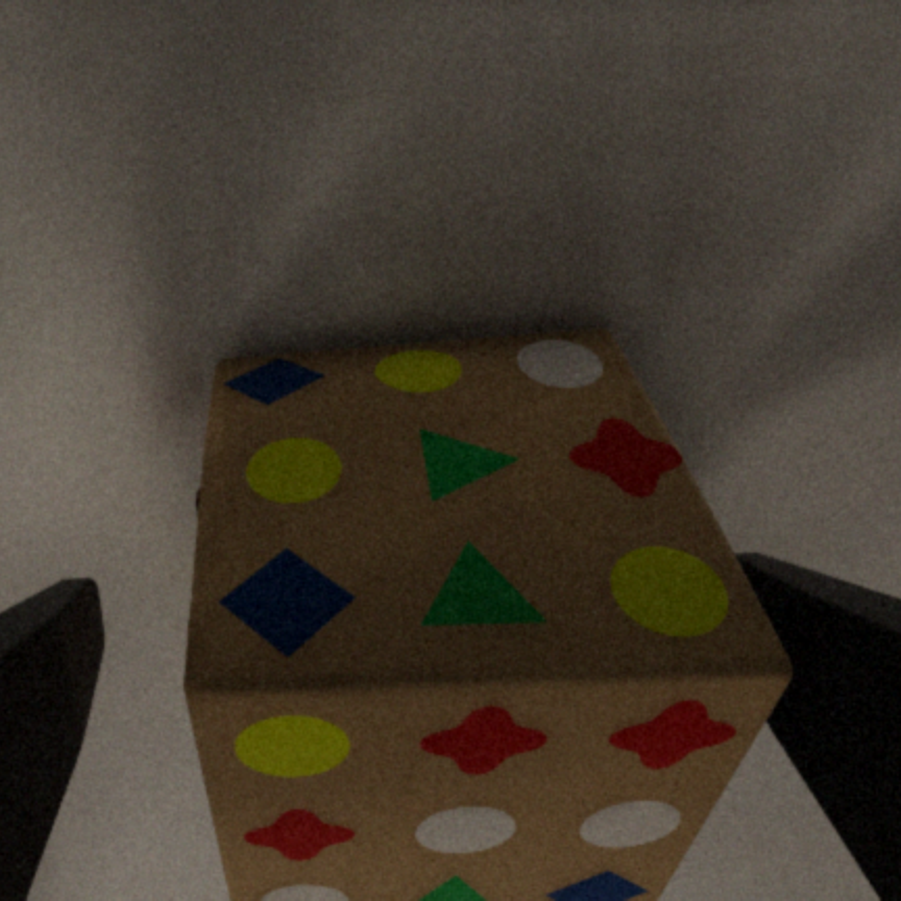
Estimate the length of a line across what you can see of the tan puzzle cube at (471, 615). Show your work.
Real size ≈ 5.5 cm
Opposite edges: (190, 615), (765, 615)
Apparent size = 765 − 190 = 575 px
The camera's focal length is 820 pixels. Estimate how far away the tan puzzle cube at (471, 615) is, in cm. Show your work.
Depth = focal length × real size ÷ apparent size = 820 × 5.5 ÷ 575 = 7.8 cm
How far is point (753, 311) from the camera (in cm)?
11.4
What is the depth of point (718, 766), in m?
0.084
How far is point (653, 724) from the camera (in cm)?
7.8
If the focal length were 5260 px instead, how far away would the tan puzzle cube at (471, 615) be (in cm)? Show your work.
Depth = focal length × real size ÷ apparent size = 5260 × 5.5 ÷ 575 = 50.3 cm
